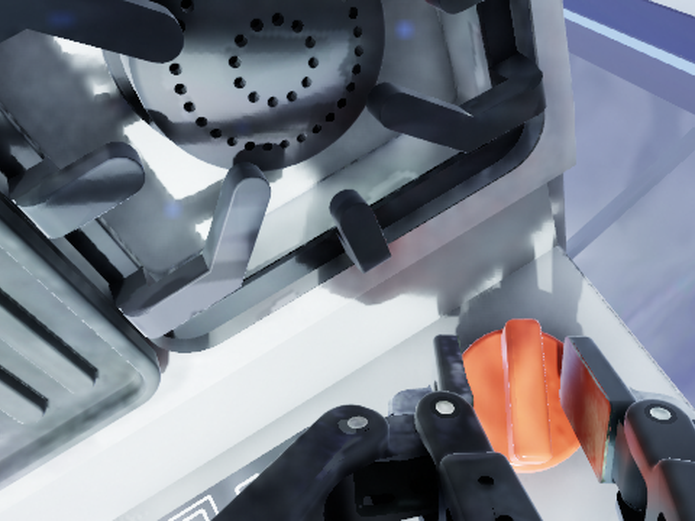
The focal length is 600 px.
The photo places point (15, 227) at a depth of 12.1 centimeters.
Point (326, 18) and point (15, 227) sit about 7.8 centimeters from each other.
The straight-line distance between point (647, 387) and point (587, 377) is 5.1 centimeters.
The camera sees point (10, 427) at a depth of 15.3 centimeters.
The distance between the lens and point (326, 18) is 13.1 centimeters.
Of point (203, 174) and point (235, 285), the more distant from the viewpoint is point (203, 174).
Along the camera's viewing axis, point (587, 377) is 14.5 centimeters out.
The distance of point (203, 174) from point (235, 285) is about 4.2 centimeters.
